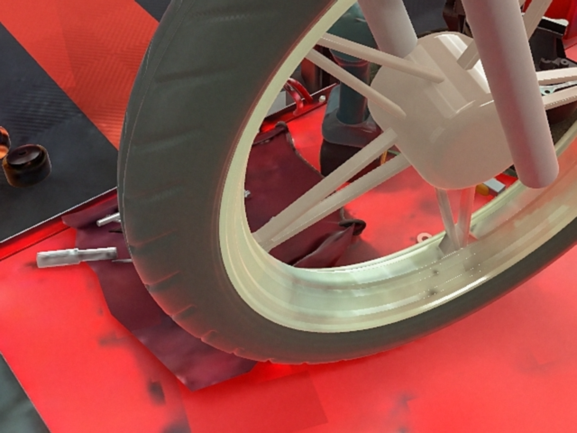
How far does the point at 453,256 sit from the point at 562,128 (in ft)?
1.153

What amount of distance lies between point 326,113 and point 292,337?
34.8 centimetres

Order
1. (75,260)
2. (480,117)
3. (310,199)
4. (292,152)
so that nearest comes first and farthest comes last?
(480,117), (310,199), (75,260), (292,152)

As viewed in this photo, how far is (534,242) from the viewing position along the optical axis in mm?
965

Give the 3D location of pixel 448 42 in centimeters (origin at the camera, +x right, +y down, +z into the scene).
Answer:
(13.0, -14.1, 78.9)

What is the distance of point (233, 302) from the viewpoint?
777 millimetres

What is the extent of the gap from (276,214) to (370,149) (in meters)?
0.333

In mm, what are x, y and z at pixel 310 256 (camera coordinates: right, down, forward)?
(24, 43, 1039)

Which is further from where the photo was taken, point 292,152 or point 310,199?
point 292,152

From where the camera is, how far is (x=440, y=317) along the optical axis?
963mm

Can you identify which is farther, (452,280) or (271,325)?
(452,280)

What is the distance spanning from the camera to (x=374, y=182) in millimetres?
826

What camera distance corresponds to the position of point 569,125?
1223 millimetres

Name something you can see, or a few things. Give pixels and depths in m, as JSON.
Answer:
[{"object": "motorcycle wheel", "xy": [283, 308], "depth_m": 0.836}, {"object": "silver stepped rod", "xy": [101, 253], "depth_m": 1.064}]

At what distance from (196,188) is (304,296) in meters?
0.236

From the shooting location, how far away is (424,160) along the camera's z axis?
76.8 cm

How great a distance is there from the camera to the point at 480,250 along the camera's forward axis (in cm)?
96.0

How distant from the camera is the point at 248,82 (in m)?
0.613
